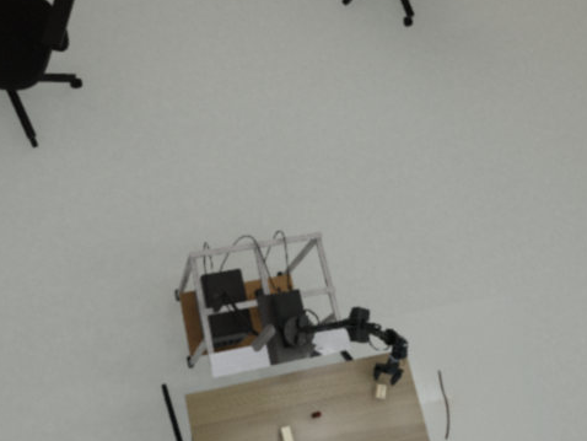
The surface at <222, 344> vs the surface at <242, 436>: is the first one nearer the camera?

No

The surface at <381, 399> nearer to the lens than the surface at <190, 334>?

Yes

Less than 1 meter between the lens and the surface at <232, 279>?

No

